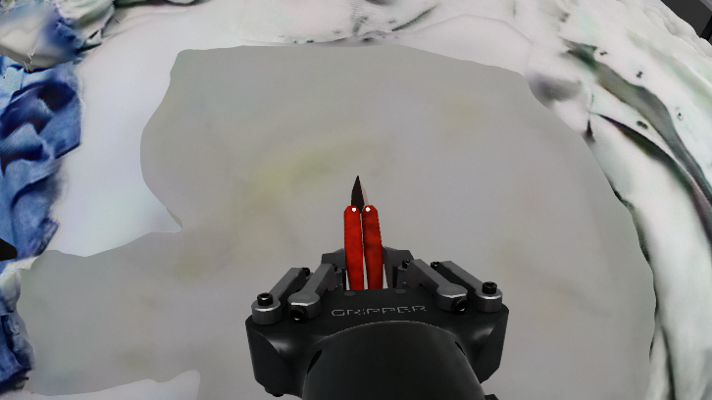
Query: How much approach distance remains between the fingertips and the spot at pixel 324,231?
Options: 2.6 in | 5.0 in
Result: 2.6 in
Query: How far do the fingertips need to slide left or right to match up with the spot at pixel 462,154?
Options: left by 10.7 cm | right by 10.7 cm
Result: right by 10.7 cm
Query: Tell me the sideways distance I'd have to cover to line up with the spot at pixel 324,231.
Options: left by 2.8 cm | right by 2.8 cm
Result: left by 2.8 cm
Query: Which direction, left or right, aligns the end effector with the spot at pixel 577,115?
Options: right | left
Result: right
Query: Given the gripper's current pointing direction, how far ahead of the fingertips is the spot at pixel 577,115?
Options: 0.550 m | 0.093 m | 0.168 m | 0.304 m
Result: 0.168 m
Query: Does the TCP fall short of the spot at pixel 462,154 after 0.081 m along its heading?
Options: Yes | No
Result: Yes
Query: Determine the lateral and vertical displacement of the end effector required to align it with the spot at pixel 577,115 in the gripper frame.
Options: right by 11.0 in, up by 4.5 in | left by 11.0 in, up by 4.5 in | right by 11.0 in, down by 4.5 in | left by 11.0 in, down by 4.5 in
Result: right by 11.0 in, up by 4.5 in
